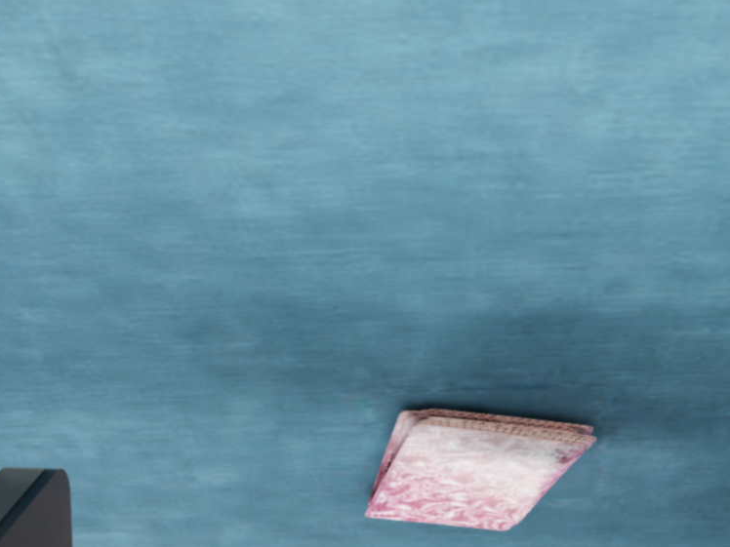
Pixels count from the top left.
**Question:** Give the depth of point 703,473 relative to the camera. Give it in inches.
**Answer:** 16.2 in

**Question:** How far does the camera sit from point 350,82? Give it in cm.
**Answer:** 24.3 cm

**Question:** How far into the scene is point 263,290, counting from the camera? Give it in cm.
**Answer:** 31.7 cm

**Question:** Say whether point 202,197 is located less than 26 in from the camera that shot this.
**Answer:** yes

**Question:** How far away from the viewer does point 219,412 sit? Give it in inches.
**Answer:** 15.2 in

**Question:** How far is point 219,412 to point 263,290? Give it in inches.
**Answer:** 3.3 in

